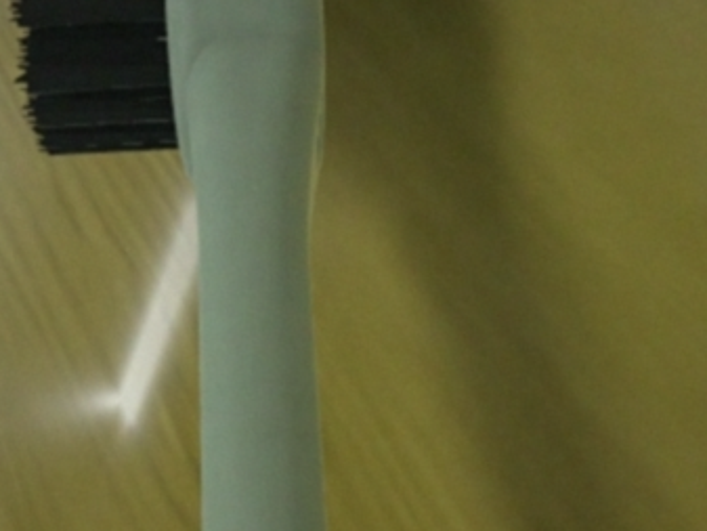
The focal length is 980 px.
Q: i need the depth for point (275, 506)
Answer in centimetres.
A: 9.7 centimetres.
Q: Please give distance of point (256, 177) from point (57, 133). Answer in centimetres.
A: 3.6 centimetres.
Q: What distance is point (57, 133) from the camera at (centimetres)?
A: 13.3 centimetres.
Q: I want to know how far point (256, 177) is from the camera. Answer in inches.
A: 4.5 inches.
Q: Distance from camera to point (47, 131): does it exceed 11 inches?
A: No.
